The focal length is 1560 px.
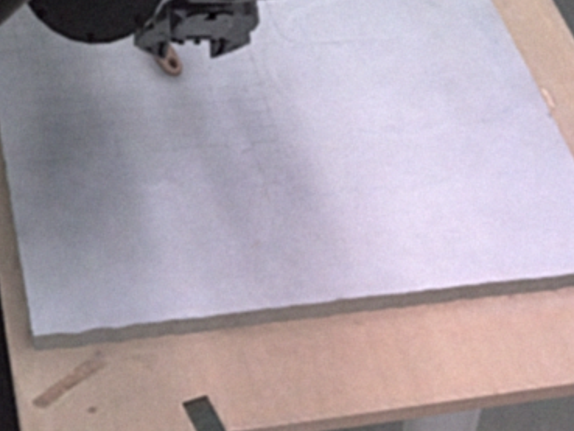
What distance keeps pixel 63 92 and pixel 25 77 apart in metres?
0.04

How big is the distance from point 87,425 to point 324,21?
529mm

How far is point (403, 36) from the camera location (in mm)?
1524

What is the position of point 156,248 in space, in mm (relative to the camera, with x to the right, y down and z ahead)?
(-108, 27, 1294)

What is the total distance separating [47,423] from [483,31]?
2.030 ft

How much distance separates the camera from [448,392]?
1229 mm

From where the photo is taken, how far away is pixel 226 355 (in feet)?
4.07

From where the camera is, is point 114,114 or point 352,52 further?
point 352,52

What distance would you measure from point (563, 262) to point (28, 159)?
468 mm

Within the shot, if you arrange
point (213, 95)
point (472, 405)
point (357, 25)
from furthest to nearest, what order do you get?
point (357, 25) > point (213, 95) > point (472, 405)

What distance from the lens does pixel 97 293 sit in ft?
4.11

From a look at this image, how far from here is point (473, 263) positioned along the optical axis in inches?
51.49

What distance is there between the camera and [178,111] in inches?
55.88

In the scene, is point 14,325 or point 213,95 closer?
point 14,325

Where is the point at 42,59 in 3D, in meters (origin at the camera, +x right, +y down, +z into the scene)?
(-0.225, -0.144, 1.458)

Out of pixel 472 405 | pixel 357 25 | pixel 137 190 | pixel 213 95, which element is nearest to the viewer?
pixel 472 405

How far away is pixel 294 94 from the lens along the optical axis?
144.9cm

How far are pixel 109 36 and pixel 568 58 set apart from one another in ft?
2.61

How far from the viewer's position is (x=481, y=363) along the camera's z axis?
125.4cm

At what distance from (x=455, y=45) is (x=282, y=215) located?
0.30 metres

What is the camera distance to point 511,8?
1.61m

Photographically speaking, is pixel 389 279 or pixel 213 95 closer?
pixel 389 279

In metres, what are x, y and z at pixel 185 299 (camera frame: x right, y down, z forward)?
(-0.081, 0.067, 1.256)
